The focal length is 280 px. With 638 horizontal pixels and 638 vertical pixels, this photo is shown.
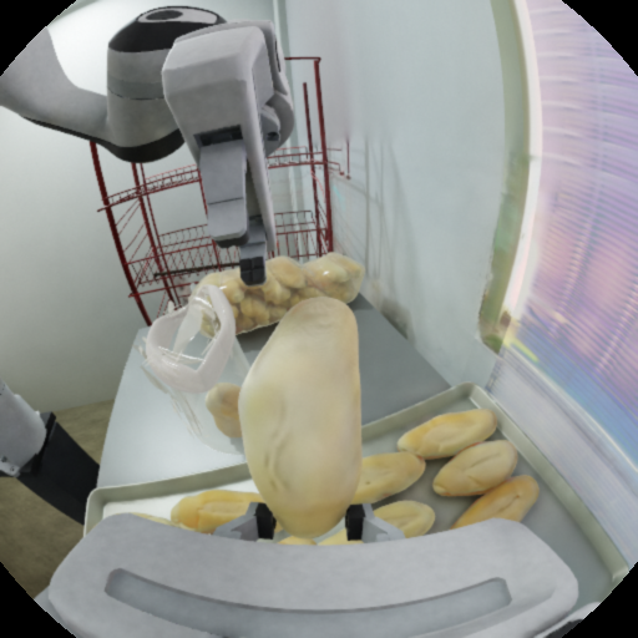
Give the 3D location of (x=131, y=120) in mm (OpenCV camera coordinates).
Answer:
(-175, -186, 168)

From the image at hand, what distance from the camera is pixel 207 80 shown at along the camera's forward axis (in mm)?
72

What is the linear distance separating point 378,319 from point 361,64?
2.317 ft

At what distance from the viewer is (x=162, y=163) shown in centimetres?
108.6

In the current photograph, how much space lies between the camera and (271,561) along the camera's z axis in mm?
77

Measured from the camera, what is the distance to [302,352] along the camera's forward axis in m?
0.13

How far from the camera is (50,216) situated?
0.93 metres

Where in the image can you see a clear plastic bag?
[211,355]

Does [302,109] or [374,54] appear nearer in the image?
[374,54]

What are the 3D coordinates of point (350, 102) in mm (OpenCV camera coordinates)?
(95, -649, 648)

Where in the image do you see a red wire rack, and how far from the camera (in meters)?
[97, 171], 0.558 meters

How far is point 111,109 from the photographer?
0.503ft

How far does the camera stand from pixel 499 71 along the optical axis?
0.23 meters

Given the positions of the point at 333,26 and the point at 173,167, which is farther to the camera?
the point at 173,167

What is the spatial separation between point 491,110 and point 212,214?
0.45 meters

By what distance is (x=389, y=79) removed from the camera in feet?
1.51

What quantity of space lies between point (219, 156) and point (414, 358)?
500mm

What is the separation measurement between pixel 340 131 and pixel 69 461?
121.0cm

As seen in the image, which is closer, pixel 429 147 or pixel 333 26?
pixel 429 147
